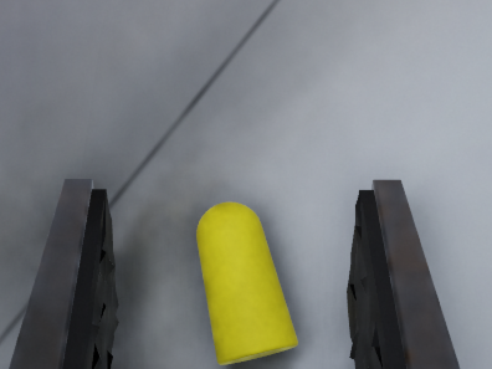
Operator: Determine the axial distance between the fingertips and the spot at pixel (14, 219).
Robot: 15 mm
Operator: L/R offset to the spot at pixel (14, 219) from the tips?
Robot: left: 36 mm
